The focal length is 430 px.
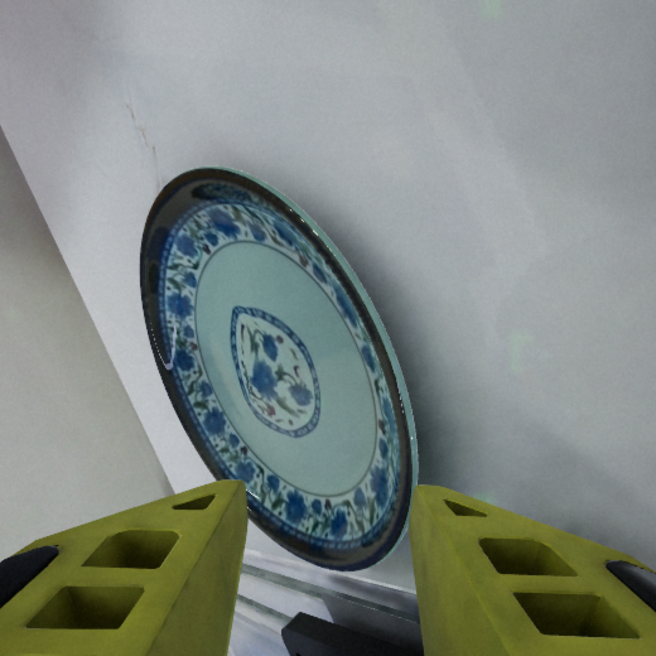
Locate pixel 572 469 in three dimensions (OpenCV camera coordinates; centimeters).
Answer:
(5.8, 3.4, 10.3)

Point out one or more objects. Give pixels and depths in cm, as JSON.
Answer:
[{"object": "pale blue-green plate", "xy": [339, 459], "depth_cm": 15.6}]

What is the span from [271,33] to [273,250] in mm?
61

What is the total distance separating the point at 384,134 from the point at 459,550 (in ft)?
0.307

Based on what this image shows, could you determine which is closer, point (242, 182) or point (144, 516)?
point (144, 516)

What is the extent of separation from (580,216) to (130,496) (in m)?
0.396

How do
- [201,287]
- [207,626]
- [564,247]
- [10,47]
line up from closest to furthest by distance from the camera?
[207,626], [564,247], [201,287], [10,47]

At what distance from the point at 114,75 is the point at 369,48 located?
0.146 meters

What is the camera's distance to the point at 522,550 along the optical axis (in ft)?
0.219

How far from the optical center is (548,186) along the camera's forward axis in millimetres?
88

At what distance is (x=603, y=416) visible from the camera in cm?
9.4

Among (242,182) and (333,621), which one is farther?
(333,621)

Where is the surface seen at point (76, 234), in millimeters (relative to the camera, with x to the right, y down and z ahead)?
(-179, -66, 303)

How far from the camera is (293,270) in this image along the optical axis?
140mm

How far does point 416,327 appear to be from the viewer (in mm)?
121

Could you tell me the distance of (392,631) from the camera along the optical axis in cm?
17.6

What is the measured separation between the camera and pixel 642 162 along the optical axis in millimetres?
77

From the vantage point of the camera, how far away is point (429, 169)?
0.104 metres
